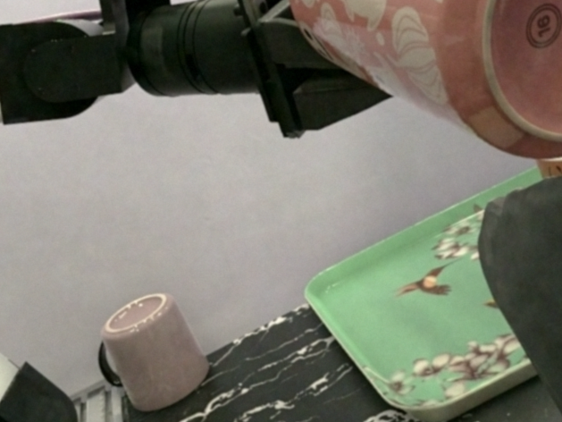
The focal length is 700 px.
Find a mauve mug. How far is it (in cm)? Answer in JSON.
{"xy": [146, 352], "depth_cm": 67.8}
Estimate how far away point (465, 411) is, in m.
0.50
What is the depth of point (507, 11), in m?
0.18
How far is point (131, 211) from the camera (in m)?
0.80
